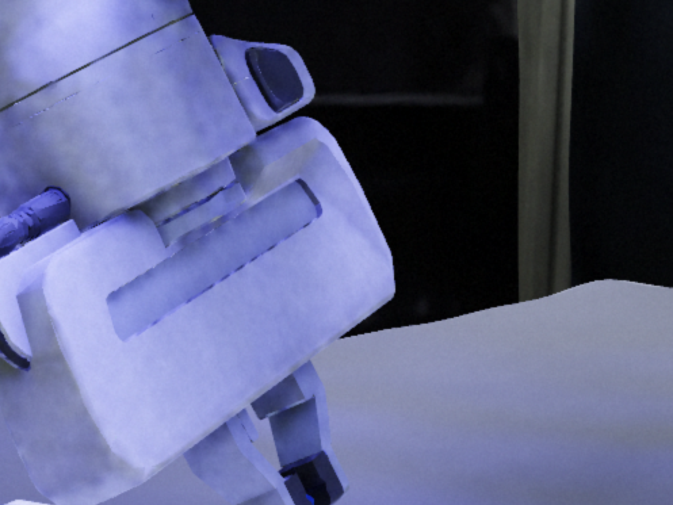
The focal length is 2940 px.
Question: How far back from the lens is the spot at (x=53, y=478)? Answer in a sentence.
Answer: The distance from the camera to the spot at (x=53, y=478) is 0.897m.

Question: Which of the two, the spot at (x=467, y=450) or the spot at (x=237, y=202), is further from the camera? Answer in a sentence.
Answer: Comparing the spot at (x=467, y=450) with the spot at (x=237, y=202), the object at greater depth is the spot at (x=467, y=450).

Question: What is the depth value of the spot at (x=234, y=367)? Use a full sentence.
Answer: The distance between the camera and the spot at (x=234, y=367) comes out to 0.949m.

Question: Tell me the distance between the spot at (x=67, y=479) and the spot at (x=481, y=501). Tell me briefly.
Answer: Straight-line distance, the spot at (x=67, y=479) to the spot at (x=481, y=501): 0.431m.

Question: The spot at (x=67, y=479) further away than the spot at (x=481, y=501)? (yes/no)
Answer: No.

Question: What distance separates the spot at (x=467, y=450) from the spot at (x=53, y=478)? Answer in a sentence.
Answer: The estimated distance from the spot at (x=53, y=478) to the spot at (x=467, y=450) is 0.518m.

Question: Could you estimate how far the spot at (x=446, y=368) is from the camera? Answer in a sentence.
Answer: From where the picture was taken, the spot at (x=446, y=368) is about 1.574m away.

